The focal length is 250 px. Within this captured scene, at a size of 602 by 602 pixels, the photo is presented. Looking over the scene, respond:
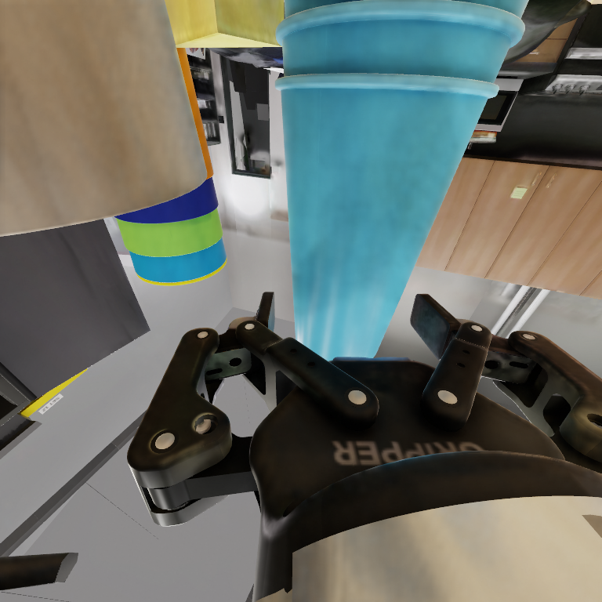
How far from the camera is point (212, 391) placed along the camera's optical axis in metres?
0.106

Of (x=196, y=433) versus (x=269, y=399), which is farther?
(x=269, y=399)

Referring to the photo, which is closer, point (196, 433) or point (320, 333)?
point (196, 433)

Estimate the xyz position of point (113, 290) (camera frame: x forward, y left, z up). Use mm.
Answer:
(888, 655, 37)

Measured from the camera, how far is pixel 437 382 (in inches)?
2.99

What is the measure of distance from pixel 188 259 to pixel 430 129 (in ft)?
0.679

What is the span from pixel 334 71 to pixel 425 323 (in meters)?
0.121

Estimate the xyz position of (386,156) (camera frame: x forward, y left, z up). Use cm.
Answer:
(7.7, -2.6, 4.4)

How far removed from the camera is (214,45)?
0.162m

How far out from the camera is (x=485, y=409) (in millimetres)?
76

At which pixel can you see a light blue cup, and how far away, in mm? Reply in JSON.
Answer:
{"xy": [404, 150], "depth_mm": 76}

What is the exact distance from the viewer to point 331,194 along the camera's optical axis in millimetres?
88

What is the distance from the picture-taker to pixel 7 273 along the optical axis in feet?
2.148

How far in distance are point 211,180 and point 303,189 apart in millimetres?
164

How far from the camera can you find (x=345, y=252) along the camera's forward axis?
100 millimetres

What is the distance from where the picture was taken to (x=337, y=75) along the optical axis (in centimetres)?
6.7

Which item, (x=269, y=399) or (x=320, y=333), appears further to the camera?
(x=320, y=333)

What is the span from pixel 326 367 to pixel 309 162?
69 mm
